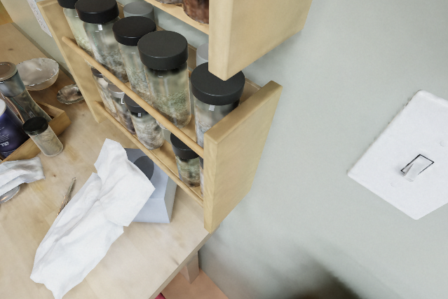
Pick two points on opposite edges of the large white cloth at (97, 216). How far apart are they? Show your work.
True span ≈ 27.1 cm
Edge pixels: (51, 290), (131, 162)
Span in the image = sqrt((131 - 51)^2 + (290 - 162)^2) = 151 px
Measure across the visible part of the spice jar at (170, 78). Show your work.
True span ≈ 4.3 cm
Edge pixels: (146, 80), (188, 78)
Span in the image = sqrt((188 - 146)^2 + (80 - 78)^2) = 42 px
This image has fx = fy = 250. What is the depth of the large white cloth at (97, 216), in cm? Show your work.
Depth = focal length * true span / span in the image = 250 * 27.1 / 151 = 44.9 cm
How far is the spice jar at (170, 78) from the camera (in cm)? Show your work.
Depth = focal length * true span / span in the image = 250 * 4.3 / 42 = 25.6 cm
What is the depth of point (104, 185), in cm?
48.4
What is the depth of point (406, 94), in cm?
17.6
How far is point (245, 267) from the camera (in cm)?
71.5
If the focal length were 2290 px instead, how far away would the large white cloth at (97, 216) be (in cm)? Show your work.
Depth = focal length * true span / span in the image = 2290 * 27.1 / 151 = 411.0 cm
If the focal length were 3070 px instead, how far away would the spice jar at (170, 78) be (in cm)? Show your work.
Depth = focal length * true span / span in the image = 3070 * 4.3 / 42 = 314.3 cm
